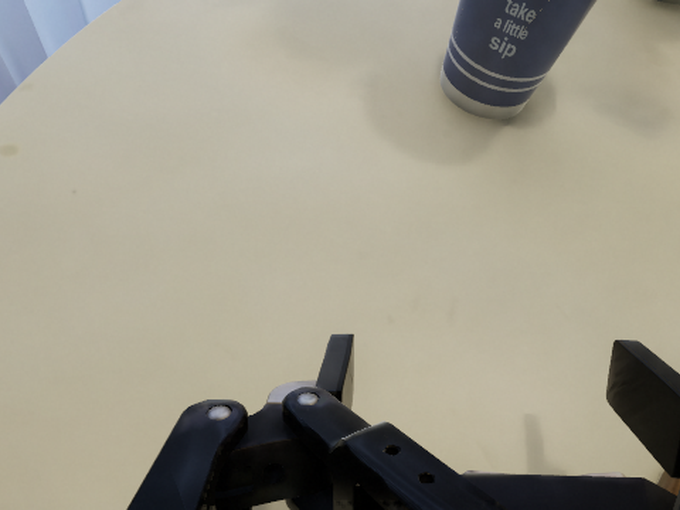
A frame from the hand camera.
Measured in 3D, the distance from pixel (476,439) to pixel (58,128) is 260 mm.
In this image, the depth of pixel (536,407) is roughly 223 mm.
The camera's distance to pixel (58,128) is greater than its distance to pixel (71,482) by 84 mm.
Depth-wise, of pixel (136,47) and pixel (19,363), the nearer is pixel (19,363).
